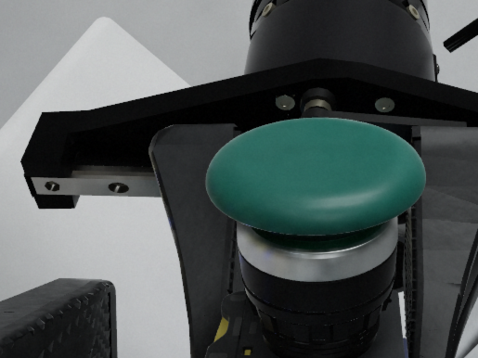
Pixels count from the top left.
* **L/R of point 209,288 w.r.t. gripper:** left
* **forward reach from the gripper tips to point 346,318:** 1 in
